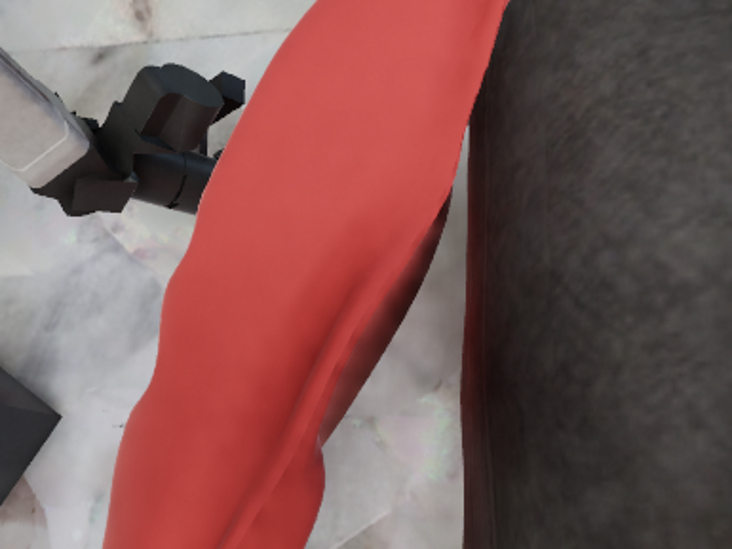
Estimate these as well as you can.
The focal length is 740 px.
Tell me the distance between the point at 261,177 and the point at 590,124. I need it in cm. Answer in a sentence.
The straight-line distance between the point at 261,177 and the point at 590,124 is 13.9 cm.

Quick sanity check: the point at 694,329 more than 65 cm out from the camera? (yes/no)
no

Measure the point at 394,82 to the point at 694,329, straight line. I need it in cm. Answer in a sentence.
Measured point to point, the point at 394,82 and the point at 694,329 are 13.6 cm apart.

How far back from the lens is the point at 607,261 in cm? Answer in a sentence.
The estimated depth of the point at 607,261 from the camera is 28.6 cm.

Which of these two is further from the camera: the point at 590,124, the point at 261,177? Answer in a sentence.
Of the point at 590,124 and the point at 261,177, the camera is farther from the point at 590,124.

